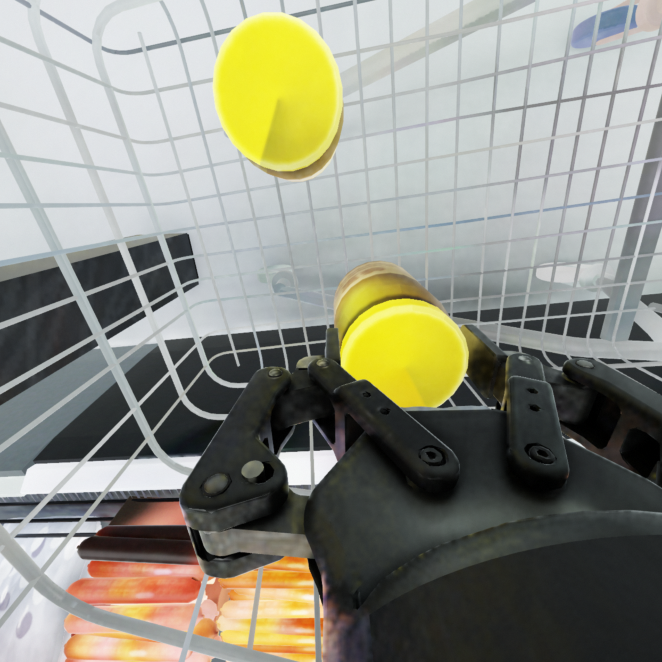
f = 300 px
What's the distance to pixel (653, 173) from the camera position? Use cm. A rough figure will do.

29 centimeters

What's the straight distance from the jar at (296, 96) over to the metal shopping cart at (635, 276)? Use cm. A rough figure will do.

39 centimeters

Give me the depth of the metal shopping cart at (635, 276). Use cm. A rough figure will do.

32 centimeters

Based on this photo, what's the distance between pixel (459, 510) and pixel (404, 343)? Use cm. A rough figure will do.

9 centimeters

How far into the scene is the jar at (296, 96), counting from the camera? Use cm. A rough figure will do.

15 centimeters

